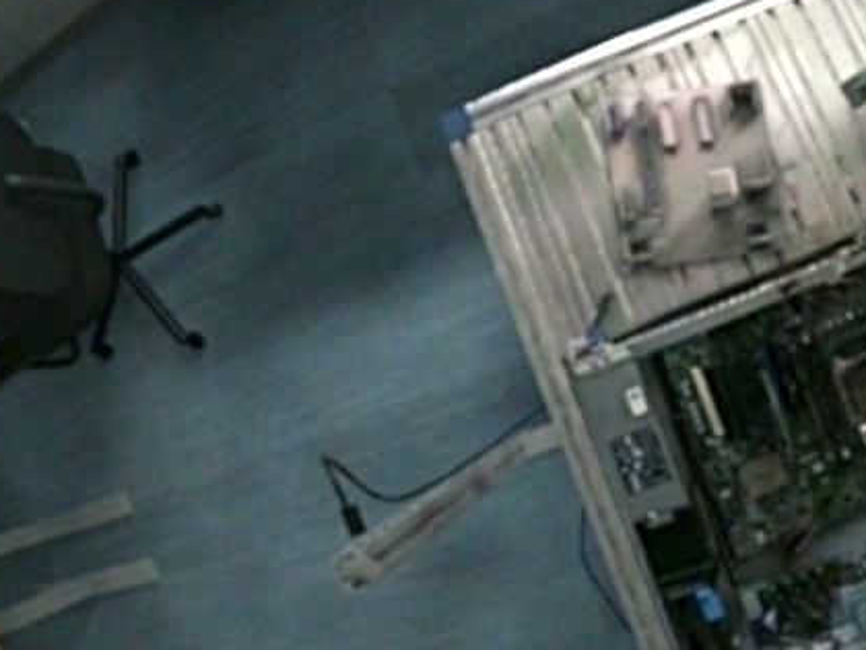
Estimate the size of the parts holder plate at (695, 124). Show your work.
Real size ≈ 21.7 cm
Opposite edges: (679, 90), (705, 259)
Apparent size = sqrt((705 - 679)^2 + (259 - 90)^2) = 171 px
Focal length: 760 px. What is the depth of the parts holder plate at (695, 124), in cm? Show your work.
Depth = focal length * real size / apparent size = 760 * 21.7 / 171 = 96.4 cm
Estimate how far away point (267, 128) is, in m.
2.001
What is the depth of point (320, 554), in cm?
189.0
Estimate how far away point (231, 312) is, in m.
1.992
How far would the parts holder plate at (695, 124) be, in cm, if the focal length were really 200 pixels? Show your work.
Depth = focal length * real size / apparent size = 200 * 21.7 / 171 = 25.4 cm
